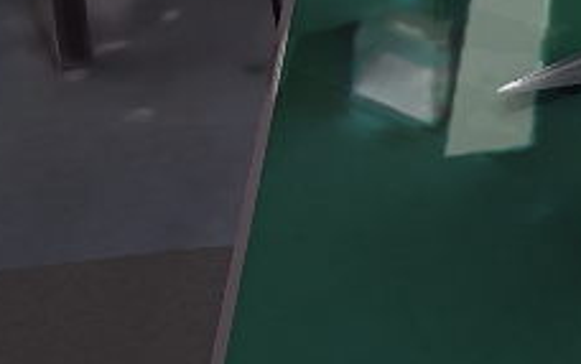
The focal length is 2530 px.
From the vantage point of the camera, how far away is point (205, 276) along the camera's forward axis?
1.391 metres

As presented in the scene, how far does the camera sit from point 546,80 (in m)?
0.761

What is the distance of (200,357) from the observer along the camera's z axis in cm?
133.2

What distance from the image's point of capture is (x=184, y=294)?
4.531ft
